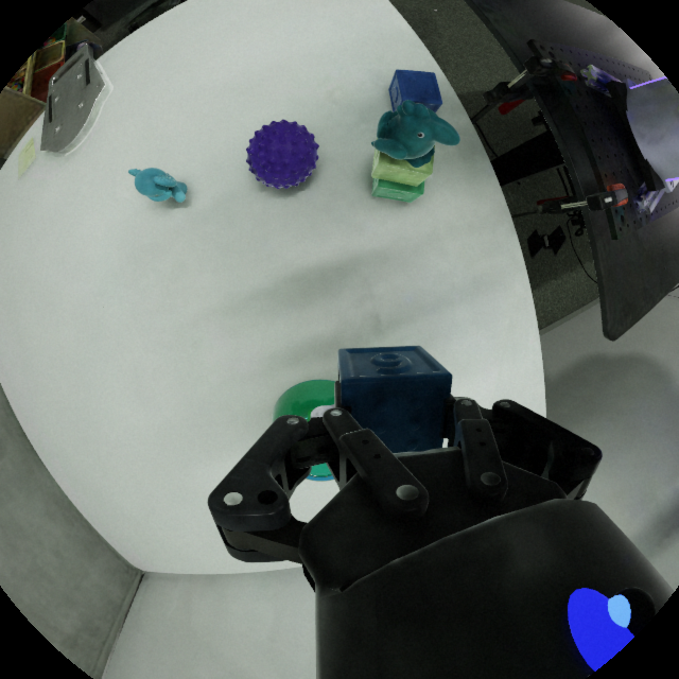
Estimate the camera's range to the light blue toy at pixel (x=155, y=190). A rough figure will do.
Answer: 26 centimeters.
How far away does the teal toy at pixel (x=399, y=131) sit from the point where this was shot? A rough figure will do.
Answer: 19 centimeters.
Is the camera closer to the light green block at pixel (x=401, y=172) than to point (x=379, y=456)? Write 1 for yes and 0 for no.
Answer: 0
